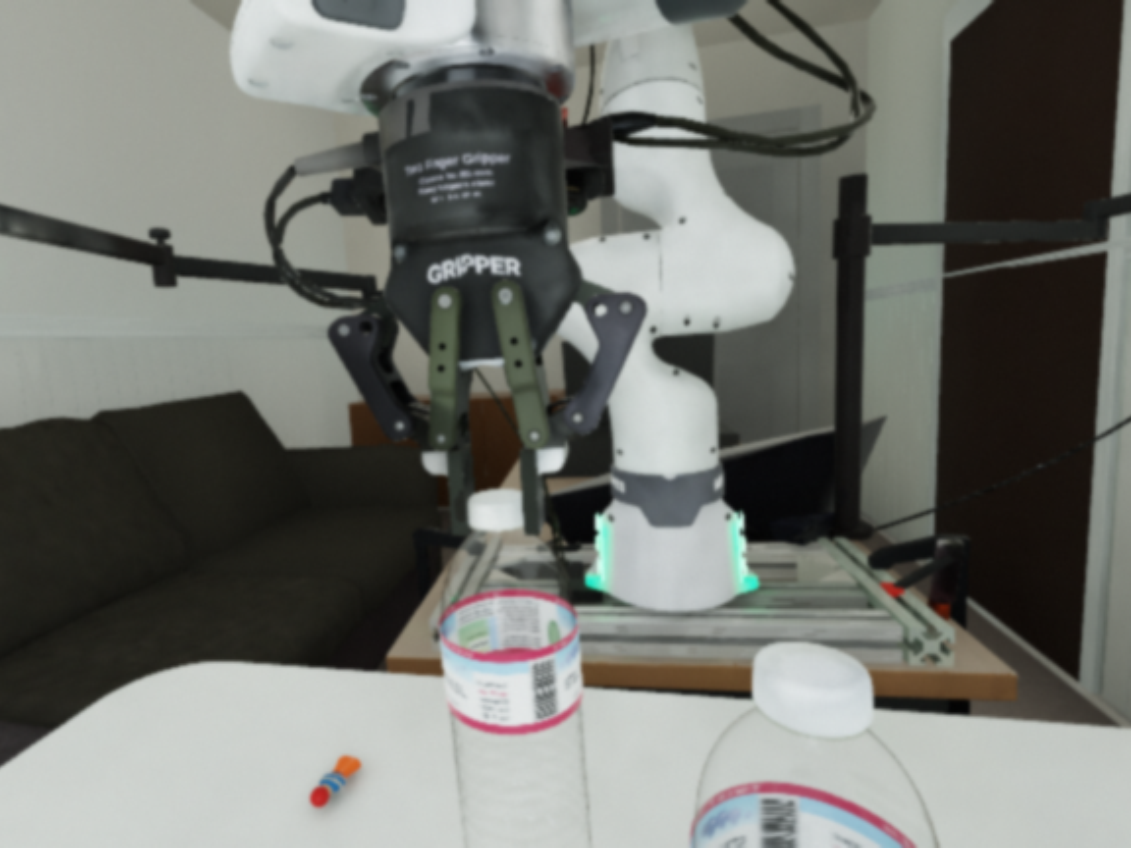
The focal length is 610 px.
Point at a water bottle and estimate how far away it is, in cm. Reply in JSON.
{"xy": [505, 742], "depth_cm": 26.1}
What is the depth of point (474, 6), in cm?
20.4
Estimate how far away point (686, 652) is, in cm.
61.4
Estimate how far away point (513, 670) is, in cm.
25.4
